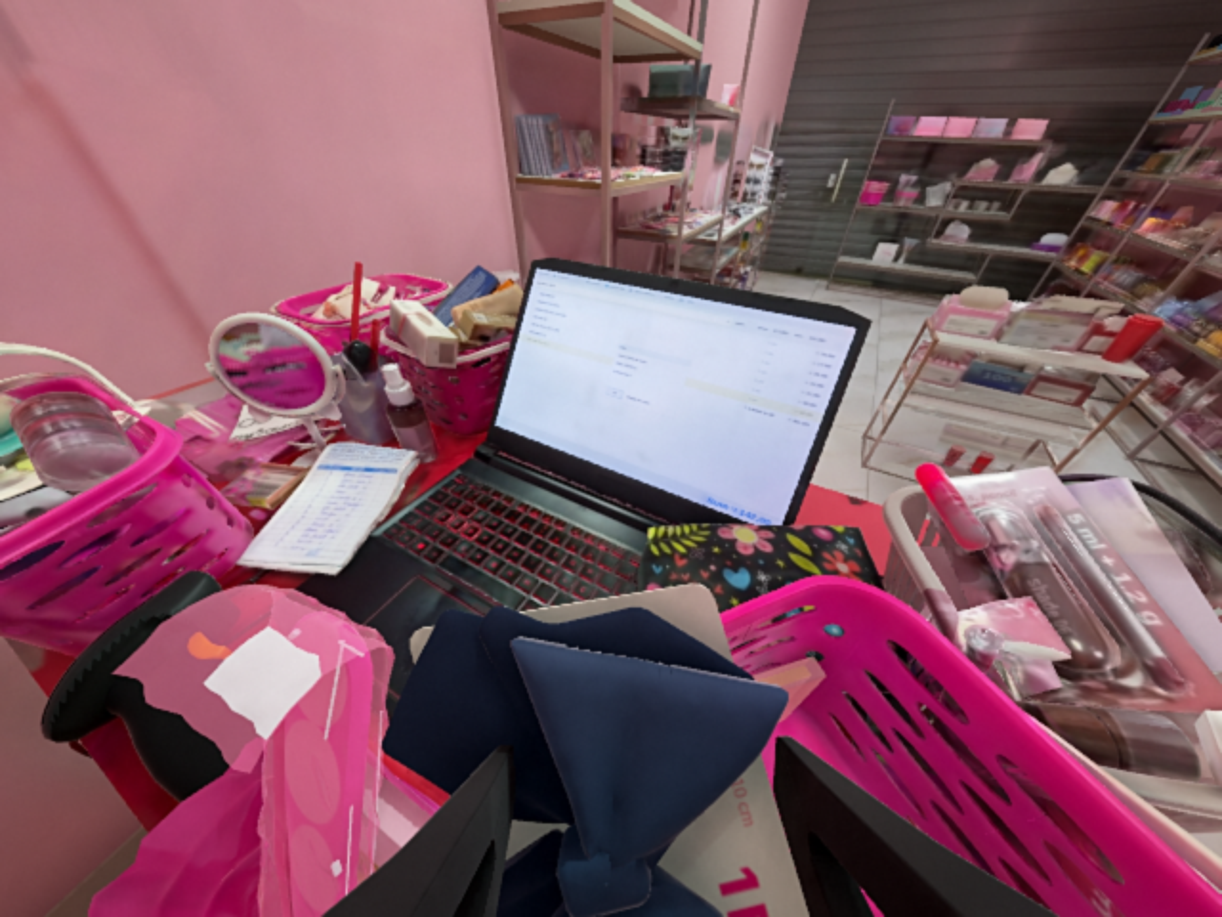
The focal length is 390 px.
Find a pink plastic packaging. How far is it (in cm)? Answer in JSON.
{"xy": [218, 663], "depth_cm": 11.9}
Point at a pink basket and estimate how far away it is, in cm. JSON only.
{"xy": [151, 467], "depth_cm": 28.4}
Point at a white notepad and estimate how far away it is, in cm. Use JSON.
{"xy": [333, 520], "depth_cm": 39.5}
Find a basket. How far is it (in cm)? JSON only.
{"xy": [1209, 528], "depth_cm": 22.1}
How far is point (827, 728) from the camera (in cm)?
26.3
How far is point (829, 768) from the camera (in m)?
0.069
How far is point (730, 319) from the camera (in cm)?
38.0
